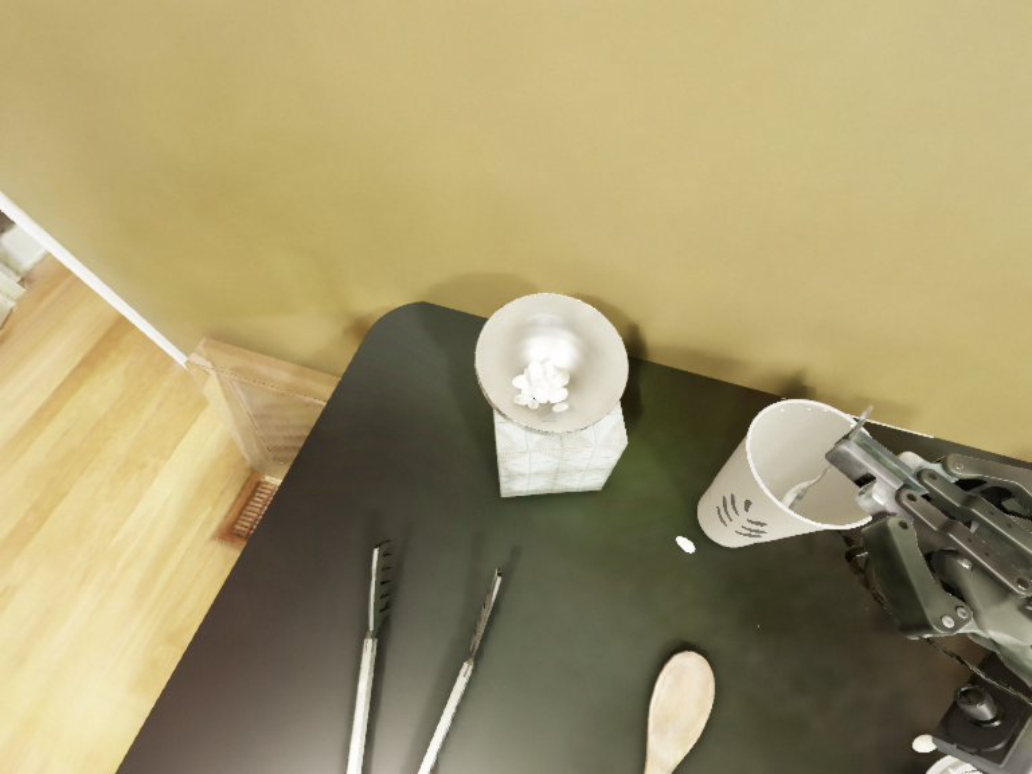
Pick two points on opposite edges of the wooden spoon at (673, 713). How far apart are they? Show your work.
Actual span ≈ 4.7 cm
Opposite edges: (649, 707), (705, 721)
Apparent span = sqrt((705 - 649)^2 + (721 - 707)^2) = 58 px
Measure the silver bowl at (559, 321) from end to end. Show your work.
Actual span ≈ 12.3 cm
Opposite edges: (496, 310), (603, 417)
Apparent span = sqrt((603 - 496)^2 + (417 - 310)^2) = 151 px
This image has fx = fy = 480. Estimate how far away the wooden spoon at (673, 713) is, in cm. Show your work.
Distance = focal length * actual span / apparent span = 480 * 4.7 / 58 = 38.9 cm
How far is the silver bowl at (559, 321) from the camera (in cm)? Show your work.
Distance = focal length * actual span / apparent span = 480 * 12.3 / 151 = 39.1 cm
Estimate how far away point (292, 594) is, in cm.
46.1
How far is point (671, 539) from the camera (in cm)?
48.5
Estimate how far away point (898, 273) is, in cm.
38.4
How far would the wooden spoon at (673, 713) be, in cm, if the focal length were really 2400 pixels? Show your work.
Distance = focal length * actual span / apparent span = 2400 * 4.7 / 58 = 194.5 cm
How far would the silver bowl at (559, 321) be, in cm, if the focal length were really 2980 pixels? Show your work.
Distance = focal length * actual span / apparent span = 2980 * 12.3 / 151 = 242.7 cm
